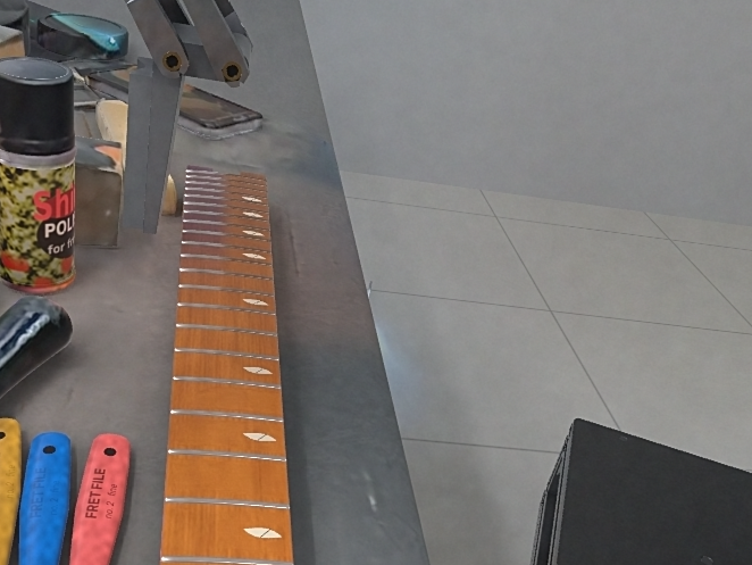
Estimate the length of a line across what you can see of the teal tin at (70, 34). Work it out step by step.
Actual size ~ 8.9 cm
Opposite edges: (36, 30), (128, 43)
Size in pixels = sqrt((128 - 36)**2 + (43 - 30)**2) = 93 px
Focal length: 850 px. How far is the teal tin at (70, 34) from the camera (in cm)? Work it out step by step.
Depth = focal length * actual size / size in pixels = 850 * 8.9 / 93 = 81.3 cm
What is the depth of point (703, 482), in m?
0.974
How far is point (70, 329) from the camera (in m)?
0.411
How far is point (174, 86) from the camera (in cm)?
28.1
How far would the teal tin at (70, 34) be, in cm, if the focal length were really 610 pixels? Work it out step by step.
Depth = focal length * actual size / size in pixels = 610 * 8.9 / 93 = 58.4 cm
